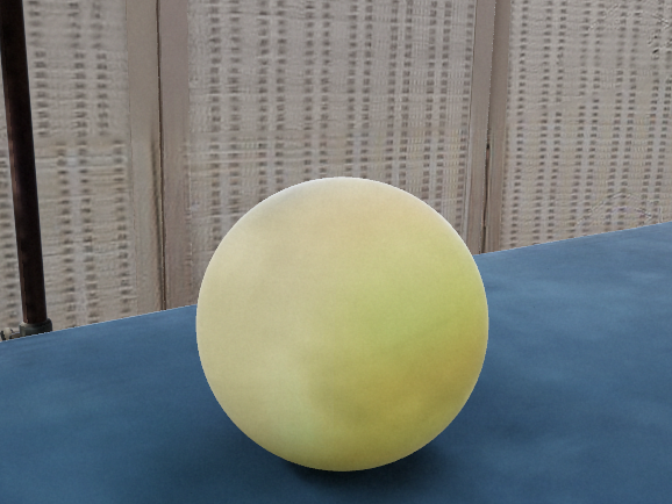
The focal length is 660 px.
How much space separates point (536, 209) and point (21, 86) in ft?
2.576

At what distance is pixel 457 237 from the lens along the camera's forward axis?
0.446ft

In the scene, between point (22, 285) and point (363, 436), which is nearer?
point (363, 436)

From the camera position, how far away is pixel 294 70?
2.835ft

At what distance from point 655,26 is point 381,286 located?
108.8cm

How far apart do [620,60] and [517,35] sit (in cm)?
17.8

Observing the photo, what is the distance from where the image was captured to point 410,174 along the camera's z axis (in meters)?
0.972

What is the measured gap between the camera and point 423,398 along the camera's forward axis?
12.1 centimetres

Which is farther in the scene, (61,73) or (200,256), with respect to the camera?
(200,256)

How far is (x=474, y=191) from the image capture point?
102.1 centimetres

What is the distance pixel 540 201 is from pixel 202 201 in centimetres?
53.6

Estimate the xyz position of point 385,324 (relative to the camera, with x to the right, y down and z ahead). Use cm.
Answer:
(0.9, 1.3, 11.6)

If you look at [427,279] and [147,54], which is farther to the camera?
[147,54]

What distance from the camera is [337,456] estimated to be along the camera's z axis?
0.126 m

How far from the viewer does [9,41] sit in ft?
1.651

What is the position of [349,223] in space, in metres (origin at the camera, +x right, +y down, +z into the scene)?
(0.003, -0.005, 0.122)

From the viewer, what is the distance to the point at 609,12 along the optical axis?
3.280ft
